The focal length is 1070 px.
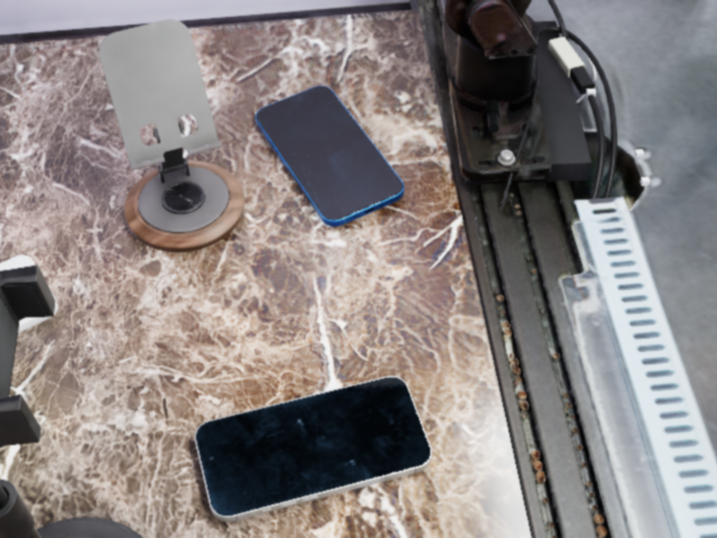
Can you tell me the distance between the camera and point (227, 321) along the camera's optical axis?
2.538ft

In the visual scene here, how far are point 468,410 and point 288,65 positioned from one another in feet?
1.280

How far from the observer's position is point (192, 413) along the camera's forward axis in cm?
72.4

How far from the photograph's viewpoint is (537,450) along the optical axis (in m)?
0.712

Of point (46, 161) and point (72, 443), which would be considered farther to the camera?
point (46, 161)

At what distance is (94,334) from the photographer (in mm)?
768

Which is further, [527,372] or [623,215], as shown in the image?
[623,215]

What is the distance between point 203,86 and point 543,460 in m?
0.360

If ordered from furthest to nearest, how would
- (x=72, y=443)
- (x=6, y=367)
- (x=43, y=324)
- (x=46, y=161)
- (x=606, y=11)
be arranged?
(x=606, y=11) → (x=46, y=161) → (x=43, y=324) → (x=72, y=443) → (x=6, y=367)

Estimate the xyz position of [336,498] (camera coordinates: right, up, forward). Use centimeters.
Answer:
(-1.4, -14.6, 68.1)

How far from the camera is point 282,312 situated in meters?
0.778

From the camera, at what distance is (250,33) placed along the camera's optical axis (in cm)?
98.9

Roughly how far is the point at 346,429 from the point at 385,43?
416 millimetres

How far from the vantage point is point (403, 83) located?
0.939 m

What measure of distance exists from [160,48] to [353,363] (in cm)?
26.7

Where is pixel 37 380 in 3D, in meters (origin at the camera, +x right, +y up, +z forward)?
(-0.225, -0.078, 0.743)

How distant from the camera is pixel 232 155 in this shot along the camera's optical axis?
885 millimetres

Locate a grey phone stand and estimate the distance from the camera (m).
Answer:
[157,86], 0.777 m
